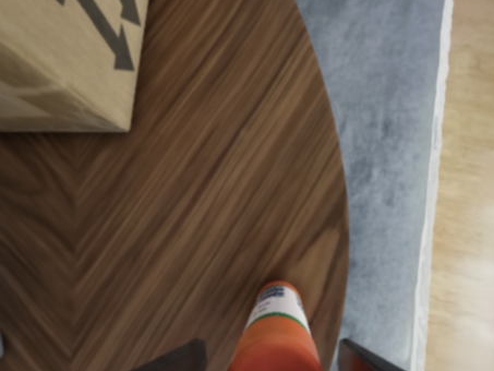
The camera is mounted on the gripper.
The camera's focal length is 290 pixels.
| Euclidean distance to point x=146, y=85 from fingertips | 18.8 cm |
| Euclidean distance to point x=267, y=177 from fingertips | 11.1 cm |
